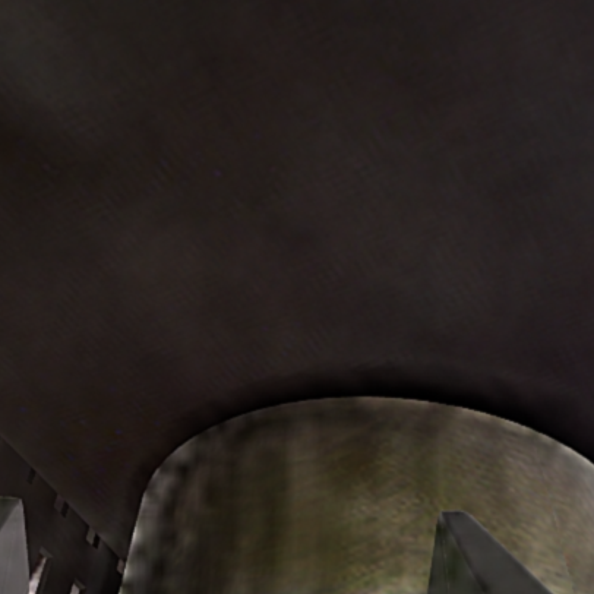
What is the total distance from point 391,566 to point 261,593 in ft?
0.109

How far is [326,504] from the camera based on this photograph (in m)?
0.280

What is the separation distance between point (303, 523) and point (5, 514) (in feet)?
0.589

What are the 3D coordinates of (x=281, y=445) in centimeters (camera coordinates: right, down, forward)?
(-0.5, 4.3, 30.2)

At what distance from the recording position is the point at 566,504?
0.294m

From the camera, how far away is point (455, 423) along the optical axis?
303 millimetres

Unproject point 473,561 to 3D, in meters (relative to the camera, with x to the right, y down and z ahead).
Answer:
(0.016, 0.024, 0.098)

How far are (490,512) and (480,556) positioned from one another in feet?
0.608

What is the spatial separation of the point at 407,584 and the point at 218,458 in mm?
78

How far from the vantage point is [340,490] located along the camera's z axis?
28.3cm

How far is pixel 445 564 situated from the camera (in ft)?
0.357

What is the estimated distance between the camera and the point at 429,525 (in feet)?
0.890

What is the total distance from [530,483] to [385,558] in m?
0.053

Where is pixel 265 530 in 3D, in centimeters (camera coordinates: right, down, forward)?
(-0.9, 6.2, 28.0)

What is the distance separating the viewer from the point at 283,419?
0.311 meters

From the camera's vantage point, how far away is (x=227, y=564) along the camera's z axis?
27.7 cm

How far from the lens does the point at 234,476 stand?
302 mm
